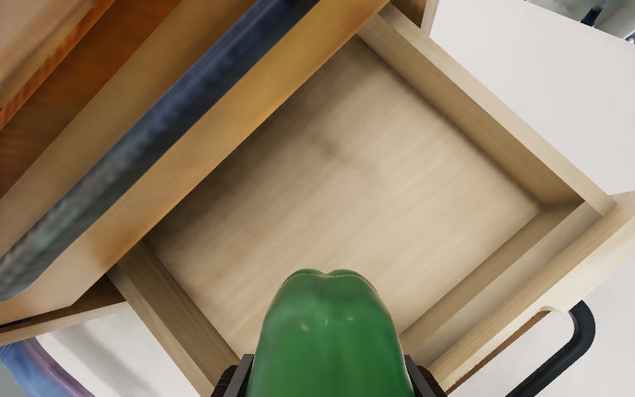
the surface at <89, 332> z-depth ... 401 mm
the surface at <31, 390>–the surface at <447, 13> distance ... 500 mm
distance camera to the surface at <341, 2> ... 180 mm
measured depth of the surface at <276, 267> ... 305 mm
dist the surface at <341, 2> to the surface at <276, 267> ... 204 mm
